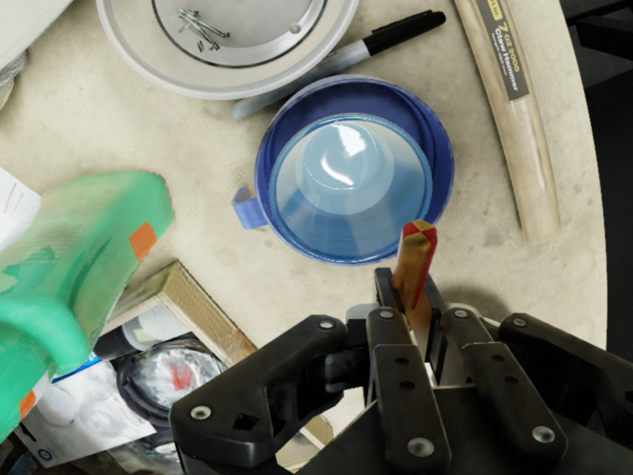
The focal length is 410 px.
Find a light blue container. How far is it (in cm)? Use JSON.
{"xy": [374, 190], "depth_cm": 24.4}
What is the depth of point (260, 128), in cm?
24.0
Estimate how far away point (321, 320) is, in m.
0.118
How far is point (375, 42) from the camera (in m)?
0.204
